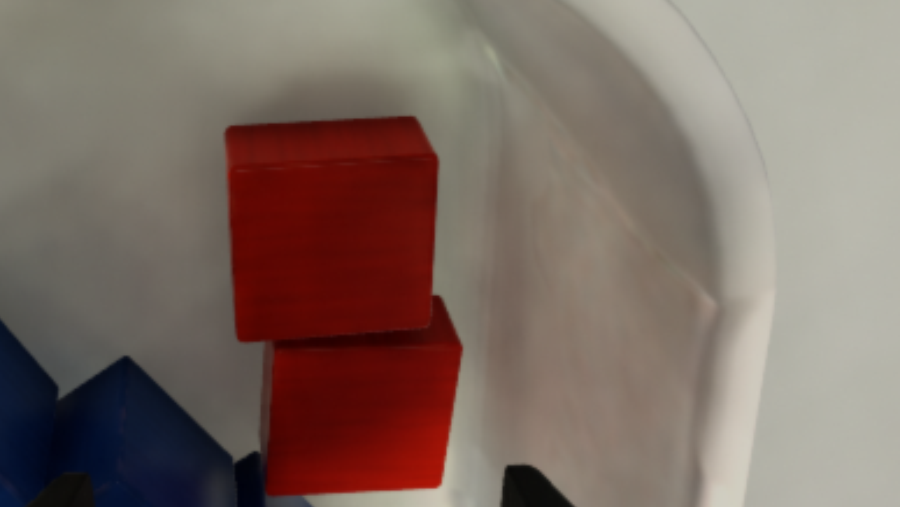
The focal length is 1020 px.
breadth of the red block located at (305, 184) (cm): 3.2
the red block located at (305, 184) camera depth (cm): 15.1
